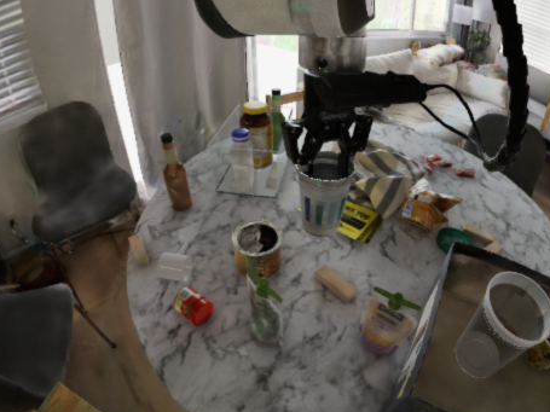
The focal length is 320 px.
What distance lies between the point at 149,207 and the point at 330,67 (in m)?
0.52

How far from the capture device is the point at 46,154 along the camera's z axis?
1235 millimetres

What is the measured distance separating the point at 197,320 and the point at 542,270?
707 mm

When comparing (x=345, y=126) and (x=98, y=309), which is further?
(x=98, y=309)

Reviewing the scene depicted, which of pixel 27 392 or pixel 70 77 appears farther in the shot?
pixel 70 77

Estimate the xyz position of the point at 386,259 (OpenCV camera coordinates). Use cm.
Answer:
(20.9, 9.9, 57.6)

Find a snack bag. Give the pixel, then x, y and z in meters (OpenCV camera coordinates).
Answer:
(428, 214), at (0.310, 0.016, 0.602)

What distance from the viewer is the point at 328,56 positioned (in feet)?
1.14

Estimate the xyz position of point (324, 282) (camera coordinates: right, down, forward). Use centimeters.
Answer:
(8.4, 12.8, 52.9)

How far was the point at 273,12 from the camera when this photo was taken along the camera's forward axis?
0.854 feet

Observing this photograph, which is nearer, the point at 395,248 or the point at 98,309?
the point at 395,248

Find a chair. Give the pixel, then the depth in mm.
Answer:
[21, 367], 630 mm

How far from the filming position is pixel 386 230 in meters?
0.64

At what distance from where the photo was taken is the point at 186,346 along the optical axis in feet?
1.44

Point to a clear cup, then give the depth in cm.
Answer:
(507,317), 39.0 cm

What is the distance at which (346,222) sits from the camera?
0.65m

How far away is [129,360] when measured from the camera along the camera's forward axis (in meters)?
1.11

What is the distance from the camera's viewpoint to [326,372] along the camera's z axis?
409mm

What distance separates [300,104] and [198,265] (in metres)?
1.73

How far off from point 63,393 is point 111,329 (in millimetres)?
956
